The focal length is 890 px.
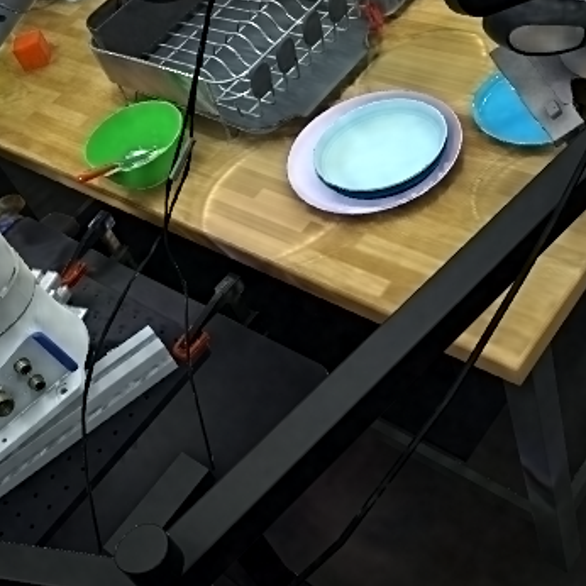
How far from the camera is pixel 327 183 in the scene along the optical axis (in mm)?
1187

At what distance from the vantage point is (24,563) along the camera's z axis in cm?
44.2

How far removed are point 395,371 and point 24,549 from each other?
0.670ft

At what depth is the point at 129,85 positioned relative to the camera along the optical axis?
4.689ft

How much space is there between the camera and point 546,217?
1.499 ft

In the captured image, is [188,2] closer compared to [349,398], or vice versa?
[349,398]

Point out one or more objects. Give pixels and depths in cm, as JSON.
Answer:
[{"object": "orange cube", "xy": [34, 53], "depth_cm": 165.1}, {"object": "dish rack", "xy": [283, 39], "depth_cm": 124.0}, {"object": "light turquoise plate", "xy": [361, 160], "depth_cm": 121.7}]

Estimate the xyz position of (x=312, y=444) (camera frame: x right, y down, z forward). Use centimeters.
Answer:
(0.9, 6.9, 41.1)

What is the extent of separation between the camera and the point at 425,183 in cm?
116.1

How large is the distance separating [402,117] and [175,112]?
34.3cm

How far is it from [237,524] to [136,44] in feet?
3.942

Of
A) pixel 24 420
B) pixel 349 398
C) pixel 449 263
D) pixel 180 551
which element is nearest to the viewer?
pixel 180 551

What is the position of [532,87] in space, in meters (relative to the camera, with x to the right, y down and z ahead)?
(0.258, -0.221, 0.955)

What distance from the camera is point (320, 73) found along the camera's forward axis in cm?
136.3

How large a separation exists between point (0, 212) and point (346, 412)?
1468 millimetres

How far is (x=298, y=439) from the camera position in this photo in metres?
0.415

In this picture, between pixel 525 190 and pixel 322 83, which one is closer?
pixel 525 190

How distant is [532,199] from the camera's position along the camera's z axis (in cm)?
46.6
